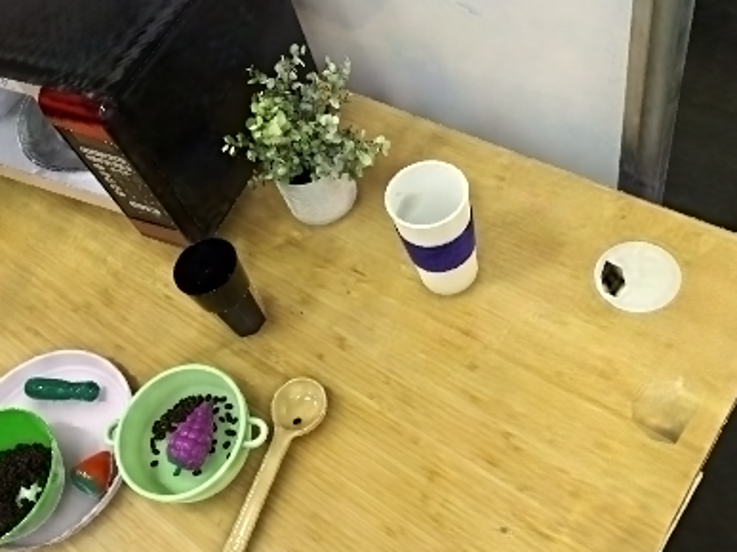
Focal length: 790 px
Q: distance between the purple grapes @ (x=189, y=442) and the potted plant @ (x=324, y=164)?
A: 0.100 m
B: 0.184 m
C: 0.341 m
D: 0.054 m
C
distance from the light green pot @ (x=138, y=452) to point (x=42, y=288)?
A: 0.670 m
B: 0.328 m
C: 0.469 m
B
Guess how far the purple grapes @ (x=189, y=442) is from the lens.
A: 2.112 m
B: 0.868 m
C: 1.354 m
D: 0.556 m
B
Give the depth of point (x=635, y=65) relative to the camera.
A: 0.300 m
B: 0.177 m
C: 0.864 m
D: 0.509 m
C
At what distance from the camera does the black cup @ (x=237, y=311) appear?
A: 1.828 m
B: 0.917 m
B
